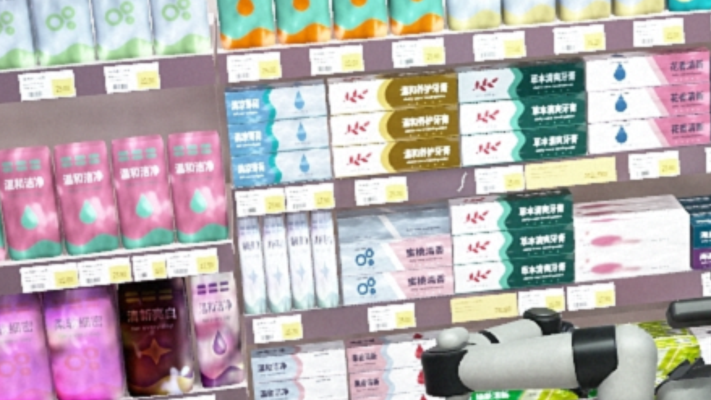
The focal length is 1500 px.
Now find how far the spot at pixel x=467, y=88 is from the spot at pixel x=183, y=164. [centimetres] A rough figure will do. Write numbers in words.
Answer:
fifty centimetres
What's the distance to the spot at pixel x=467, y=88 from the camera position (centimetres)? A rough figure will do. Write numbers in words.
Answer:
two hundred fifty-seven centimetres
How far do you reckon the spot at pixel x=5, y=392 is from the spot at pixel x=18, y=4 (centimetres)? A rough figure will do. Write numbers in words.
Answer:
seventy centimetres
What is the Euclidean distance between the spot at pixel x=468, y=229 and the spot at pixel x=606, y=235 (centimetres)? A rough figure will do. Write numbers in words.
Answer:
twenty-five centimetres
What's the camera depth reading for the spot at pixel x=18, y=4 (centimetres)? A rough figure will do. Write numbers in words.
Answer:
two hundred forty-six centimetres
